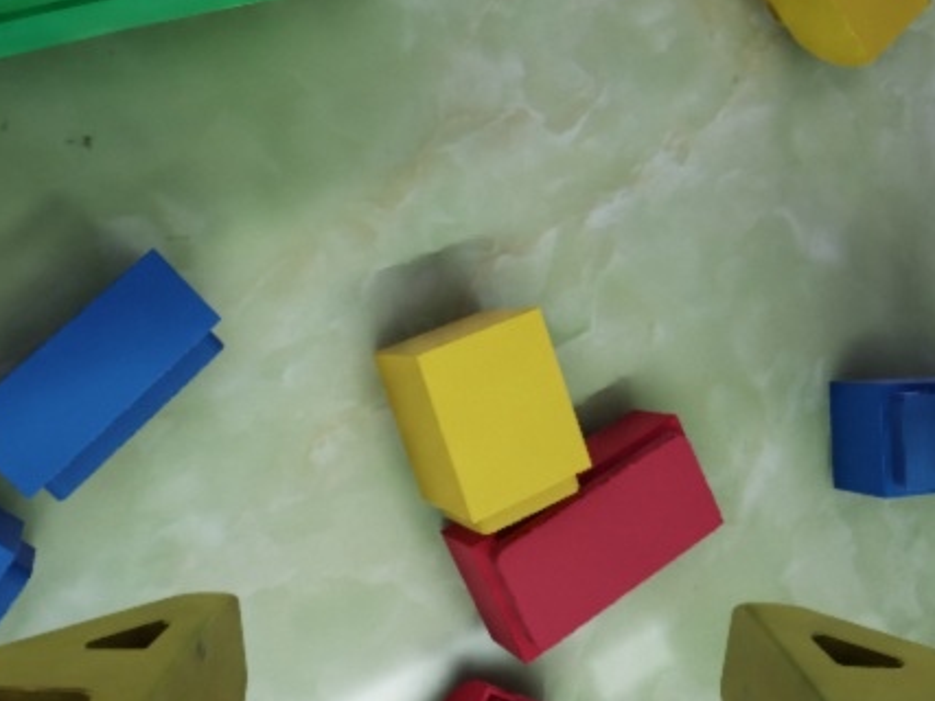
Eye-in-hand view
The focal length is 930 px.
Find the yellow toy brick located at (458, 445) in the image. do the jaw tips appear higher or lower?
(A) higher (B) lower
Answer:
B
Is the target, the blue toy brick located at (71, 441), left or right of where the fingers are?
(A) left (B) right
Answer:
A
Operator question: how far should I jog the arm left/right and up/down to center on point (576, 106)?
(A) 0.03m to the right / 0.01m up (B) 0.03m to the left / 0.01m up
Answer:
A
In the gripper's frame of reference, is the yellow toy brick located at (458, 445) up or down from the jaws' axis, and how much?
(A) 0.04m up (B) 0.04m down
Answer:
B
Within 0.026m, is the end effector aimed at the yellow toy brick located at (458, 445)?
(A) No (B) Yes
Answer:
A
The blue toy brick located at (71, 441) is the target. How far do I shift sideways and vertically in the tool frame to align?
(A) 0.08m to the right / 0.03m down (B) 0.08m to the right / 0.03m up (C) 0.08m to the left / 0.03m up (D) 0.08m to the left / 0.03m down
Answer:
D
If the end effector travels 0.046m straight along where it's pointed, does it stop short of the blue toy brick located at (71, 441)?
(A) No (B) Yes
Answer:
B
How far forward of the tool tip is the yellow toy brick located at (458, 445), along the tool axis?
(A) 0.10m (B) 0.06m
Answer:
A
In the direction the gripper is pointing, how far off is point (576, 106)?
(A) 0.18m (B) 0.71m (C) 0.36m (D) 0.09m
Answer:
A
